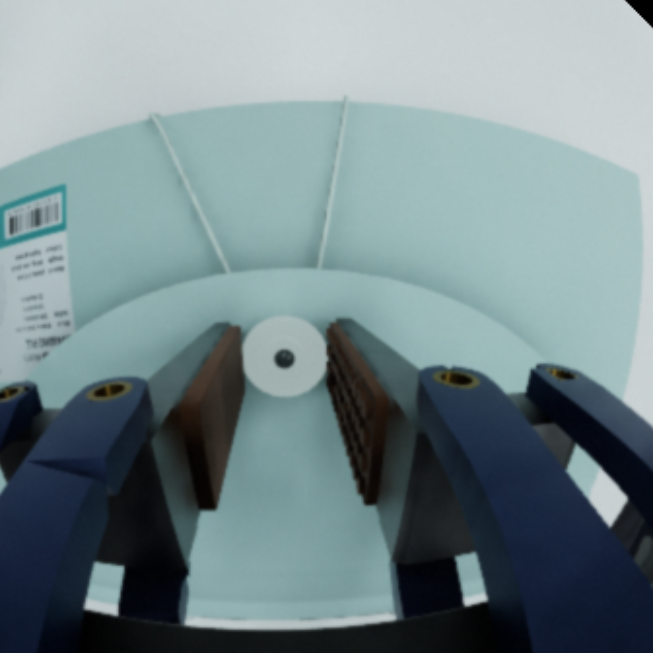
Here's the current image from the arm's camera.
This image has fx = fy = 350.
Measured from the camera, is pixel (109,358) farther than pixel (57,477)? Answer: yes
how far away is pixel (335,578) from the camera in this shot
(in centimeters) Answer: approximately 13.3 centimetres
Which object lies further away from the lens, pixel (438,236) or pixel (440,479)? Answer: pixel (438,236)
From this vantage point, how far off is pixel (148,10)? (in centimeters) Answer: approximately 11.8 centimetres
